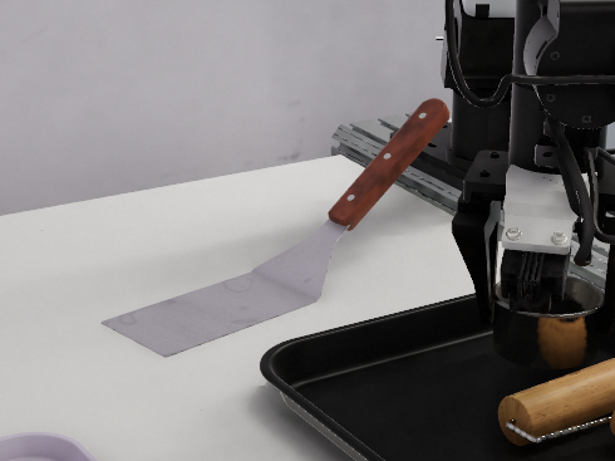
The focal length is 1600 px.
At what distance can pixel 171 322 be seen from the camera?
105.5cm

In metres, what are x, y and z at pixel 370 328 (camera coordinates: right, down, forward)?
(0.039, 0.061, 0.996)

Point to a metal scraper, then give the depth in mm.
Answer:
[221, 313], 1068 mm

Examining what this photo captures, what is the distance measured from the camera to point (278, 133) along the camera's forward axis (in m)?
1.414

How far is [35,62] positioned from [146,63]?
0.097 meters

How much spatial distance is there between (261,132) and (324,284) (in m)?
0.318

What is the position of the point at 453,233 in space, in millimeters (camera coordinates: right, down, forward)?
(87, 1, 945)

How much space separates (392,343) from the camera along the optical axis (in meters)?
1.003

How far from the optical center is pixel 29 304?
3.556 ft

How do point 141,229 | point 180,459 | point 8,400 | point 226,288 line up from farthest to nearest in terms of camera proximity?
point 141,229 → point 226,288 → point 8,400 → point 180,459

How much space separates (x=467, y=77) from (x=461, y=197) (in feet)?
0.953

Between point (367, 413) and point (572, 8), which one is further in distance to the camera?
point (367, 413)

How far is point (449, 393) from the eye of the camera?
959mm

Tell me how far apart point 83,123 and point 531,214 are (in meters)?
0.531

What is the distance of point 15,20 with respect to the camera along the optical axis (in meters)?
1.252

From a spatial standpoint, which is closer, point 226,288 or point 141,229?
point 226,288

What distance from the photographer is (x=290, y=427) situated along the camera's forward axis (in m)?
0.922

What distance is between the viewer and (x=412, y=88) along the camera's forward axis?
147.7 cm
